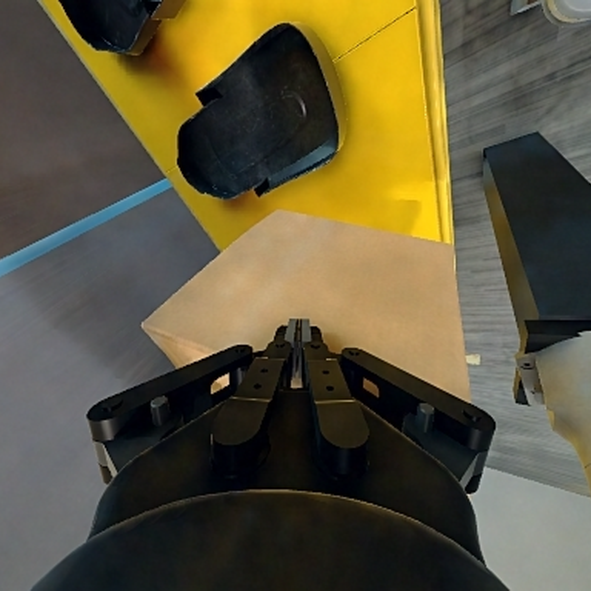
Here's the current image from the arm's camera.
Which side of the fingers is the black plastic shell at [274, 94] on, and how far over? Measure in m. Left 0.036 m.
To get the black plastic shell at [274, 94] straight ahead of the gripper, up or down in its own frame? Up.
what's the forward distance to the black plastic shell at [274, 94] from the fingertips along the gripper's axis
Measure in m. 0.219 m.
